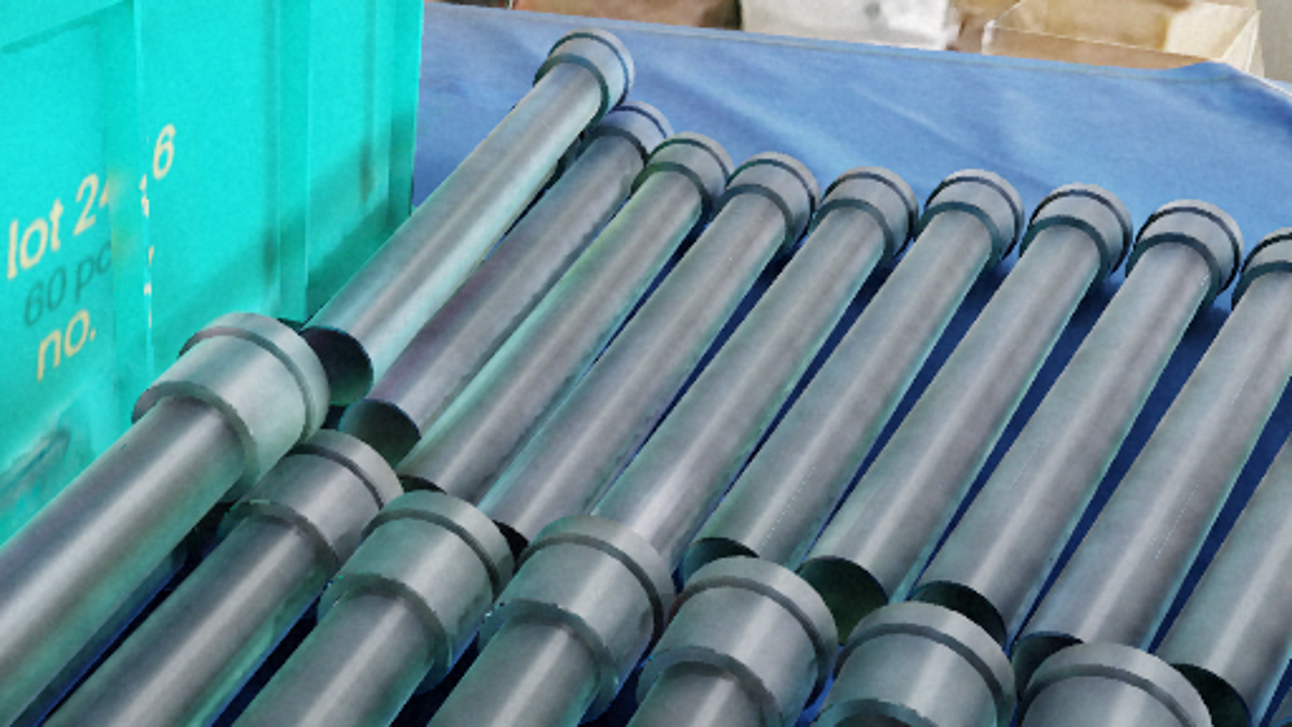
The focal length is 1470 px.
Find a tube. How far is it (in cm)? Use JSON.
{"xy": [410, 283], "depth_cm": 40.2}
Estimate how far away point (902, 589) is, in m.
0.326
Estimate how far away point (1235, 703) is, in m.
0.313
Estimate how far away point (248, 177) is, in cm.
40.7
